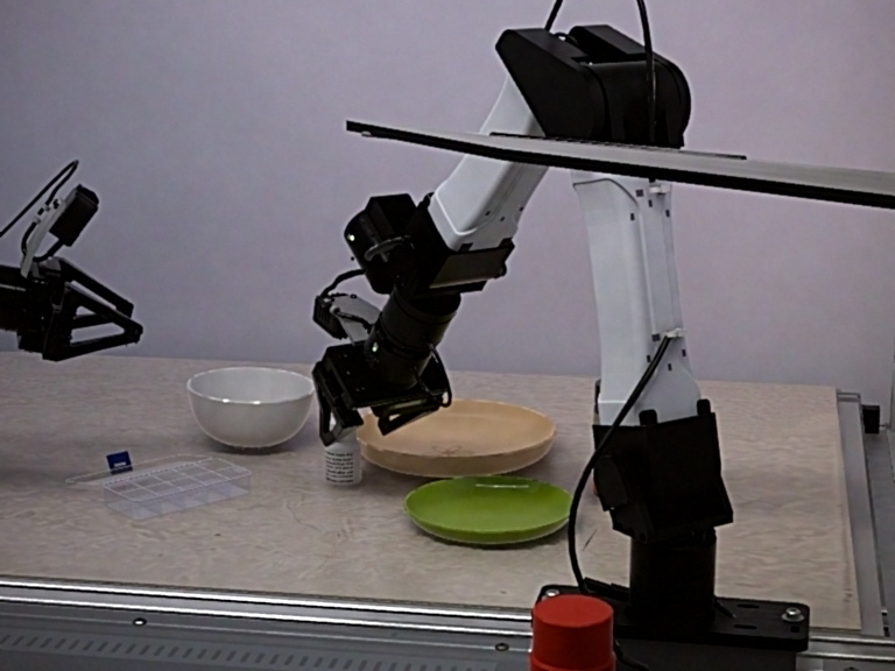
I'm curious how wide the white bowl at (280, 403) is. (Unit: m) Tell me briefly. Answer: roughly 0.12 m
